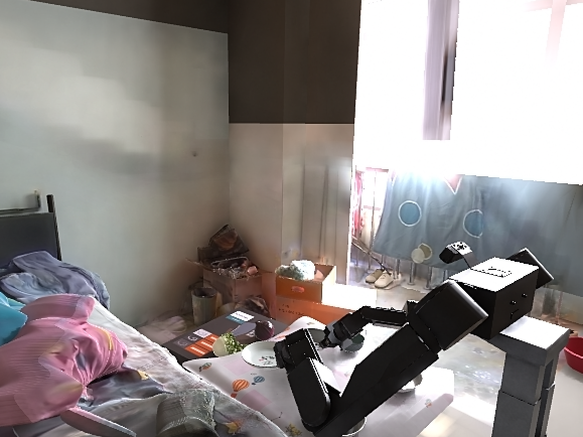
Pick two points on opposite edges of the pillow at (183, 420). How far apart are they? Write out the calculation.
Actual span ≈ 15.9 cm
Edge pixels: (155, 425), (212, 417)
Span in pixels = √((212 - 155)² + (425 - 417)²) = 58 px
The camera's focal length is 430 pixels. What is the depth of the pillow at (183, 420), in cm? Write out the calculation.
Distance from the camera = focal length · actual span / span in pixels = 430 · 15.9 / 58 = 117.9 cm
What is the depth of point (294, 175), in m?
2.874
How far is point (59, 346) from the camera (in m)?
1.253
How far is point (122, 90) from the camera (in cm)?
256.0
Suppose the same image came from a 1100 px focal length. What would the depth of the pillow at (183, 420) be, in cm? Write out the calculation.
Distance from the camera = focal length · actual span / span in pixels = 1100 · 15.9 / 58 = 301.6 cm
